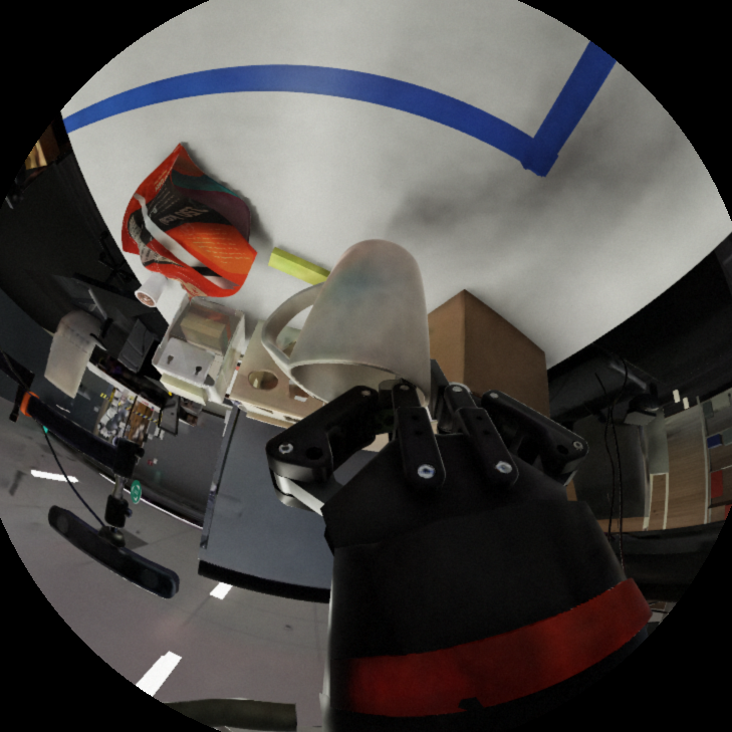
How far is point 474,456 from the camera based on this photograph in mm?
84

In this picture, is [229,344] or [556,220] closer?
[556,220]

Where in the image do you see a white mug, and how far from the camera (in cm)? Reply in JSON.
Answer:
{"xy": [341, 344], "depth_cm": 12.0}

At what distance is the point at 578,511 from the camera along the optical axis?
3.8 centimetres

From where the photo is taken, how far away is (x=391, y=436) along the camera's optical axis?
128 mm

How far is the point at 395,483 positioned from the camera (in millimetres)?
76

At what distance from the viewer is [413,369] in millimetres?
125

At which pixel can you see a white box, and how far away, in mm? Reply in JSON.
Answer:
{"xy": [222, 337], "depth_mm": 396}

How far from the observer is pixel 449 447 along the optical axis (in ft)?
0.303

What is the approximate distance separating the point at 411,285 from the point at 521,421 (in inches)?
3.71

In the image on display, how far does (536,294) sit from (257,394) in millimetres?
399

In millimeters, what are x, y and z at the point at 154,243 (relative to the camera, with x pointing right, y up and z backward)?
(-202, 117, -185)

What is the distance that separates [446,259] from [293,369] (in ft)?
0.642

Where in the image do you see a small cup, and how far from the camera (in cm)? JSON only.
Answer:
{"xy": [145, 293], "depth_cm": 32.0}

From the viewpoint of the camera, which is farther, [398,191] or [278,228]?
[278,228]

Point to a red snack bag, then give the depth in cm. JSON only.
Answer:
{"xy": [208, 258], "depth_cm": 23.0}

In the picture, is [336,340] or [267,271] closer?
[336,340]

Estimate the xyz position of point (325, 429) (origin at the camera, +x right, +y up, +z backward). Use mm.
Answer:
(-15, -23, -96)

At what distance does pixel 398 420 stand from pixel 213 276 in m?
0.252

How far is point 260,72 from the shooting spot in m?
0.103

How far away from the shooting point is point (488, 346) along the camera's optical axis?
27.7 centimetres
